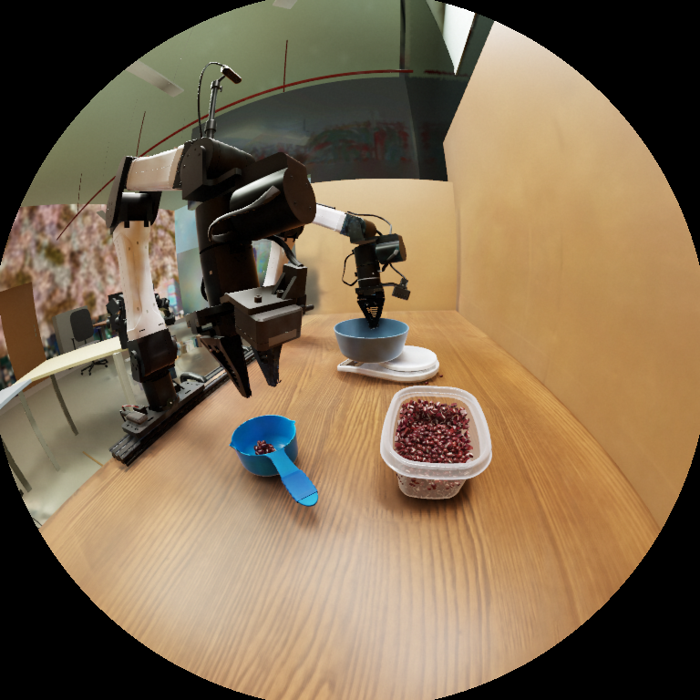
From the lens, the blue scoop at pixel (268,465) is about 261 millimetres away.
The estimated depth of the bowl at pixel (386,334) from the camera is 615 millimetres.
The distance between the lens and the clear plastic container at pixel (447,395) is 326 millimetres.
The distance of the spot at (455,342) from the blue scoop at pixel (268,465) is about 671 millimetres.
The range from the camera to the spot at (464,498) is 226 millimetres.
